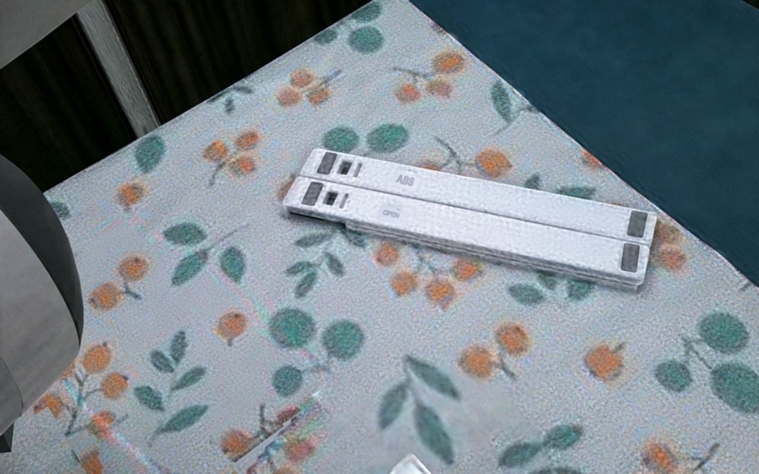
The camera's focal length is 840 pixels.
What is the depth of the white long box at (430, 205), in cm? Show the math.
True size ≈ 26.5 cm
Endpoints: (296, 177), (649, 253)
Apparent size = √((649 - 296)² + (253 - 177)²) = 361 px
Depth = focal length · true size / apparent size = 840 · 26.5 / 361 = 61.7 cm
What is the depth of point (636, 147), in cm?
65.3
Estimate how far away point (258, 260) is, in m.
0.622
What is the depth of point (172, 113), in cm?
128.1
